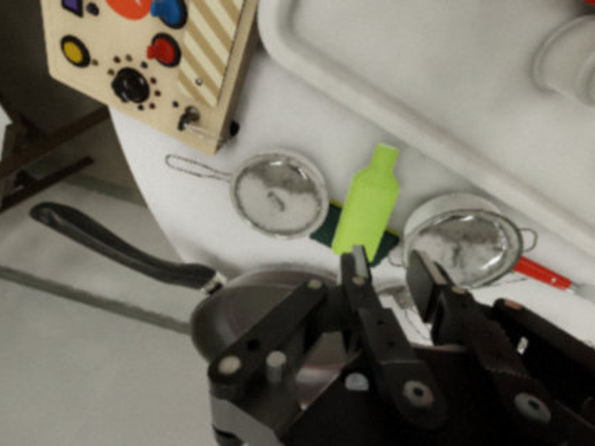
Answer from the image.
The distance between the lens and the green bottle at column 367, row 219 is 267 mm.
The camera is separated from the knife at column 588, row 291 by 307 mm.
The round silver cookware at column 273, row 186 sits 277 mm from the camera.
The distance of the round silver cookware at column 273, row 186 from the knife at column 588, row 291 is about 351 mm.
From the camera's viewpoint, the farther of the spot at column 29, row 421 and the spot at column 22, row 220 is the spot at column 22, row 220.
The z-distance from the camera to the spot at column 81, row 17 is 220 mm.
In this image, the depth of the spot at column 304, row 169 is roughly 262 mm.
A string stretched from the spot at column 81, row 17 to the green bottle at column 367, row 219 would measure 269 mm.
